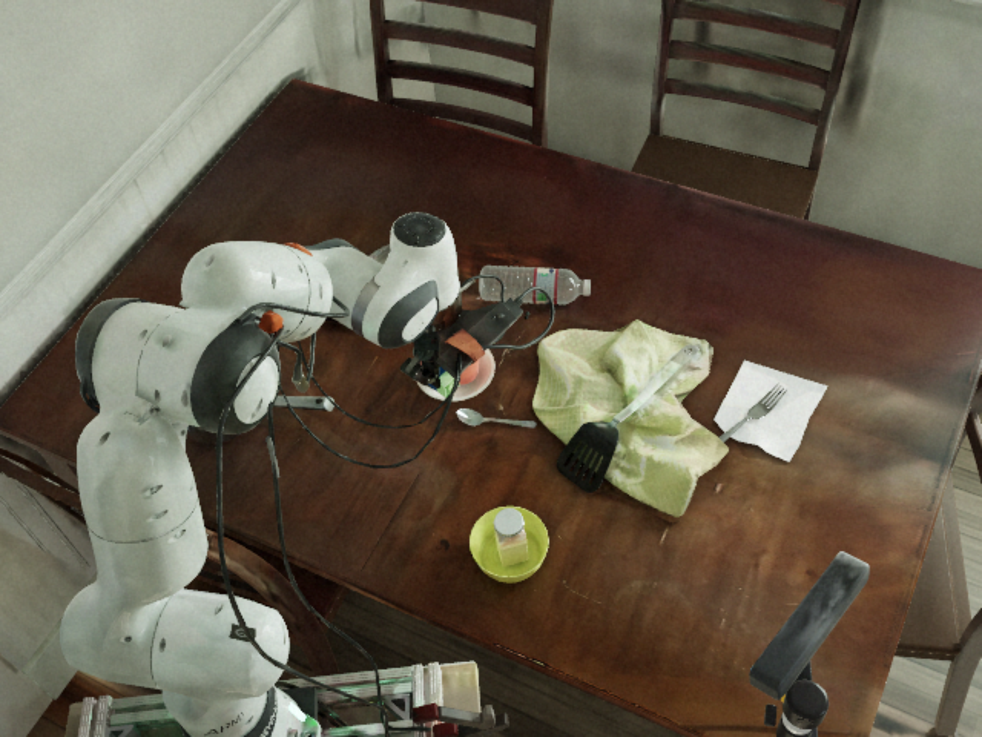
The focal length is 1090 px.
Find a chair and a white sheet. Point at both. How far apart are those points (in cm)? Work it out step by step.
Chair: pixel (523, 11), depth ≈ 227.5 cm
White sheet: pixel (778, 423), depth ≈ 178.9 cm
Gap across the image ≈ 92.8 cm
Depth gap = 227.5 - 178.9 = 48.6 cm
Total distance = sqrt(gap across the image^2 + depth gap^2) = sqrt(92.8^2 + 48.6^2) = 104.8 cm
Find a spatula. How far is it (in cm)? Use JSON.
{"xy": [599, 439], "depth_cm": 172.3}
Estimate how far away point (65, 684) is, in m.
2.39
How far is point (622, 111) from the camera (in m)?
2.83
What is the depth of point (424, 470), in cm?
178.1
